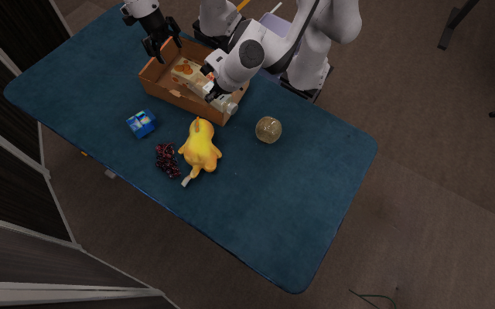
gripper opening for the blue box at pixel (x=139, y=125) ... 0.098 meters
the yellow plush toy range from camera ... 1.005 meters
